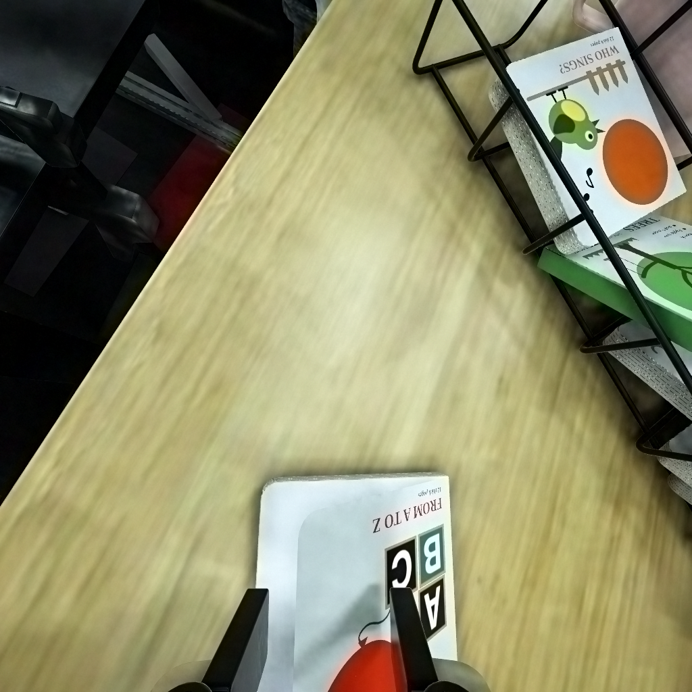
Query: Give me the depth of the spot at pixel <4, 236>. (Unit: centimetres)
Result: about 19.2 cm
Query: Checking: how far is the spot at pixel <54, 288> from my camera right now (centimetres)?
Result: about 81.4 cm
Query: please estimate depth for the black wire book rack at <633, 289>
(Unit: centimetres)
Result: about 15.0 cm
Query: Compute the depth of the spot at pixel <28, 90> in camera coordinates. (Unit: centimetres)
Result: about 20.7 cm
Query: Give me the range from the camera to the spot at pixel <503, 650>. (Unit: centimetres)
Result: about 16.3 cm
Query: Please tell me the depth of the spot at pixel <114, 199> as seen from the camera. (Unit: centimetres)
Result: about 24.2 cm
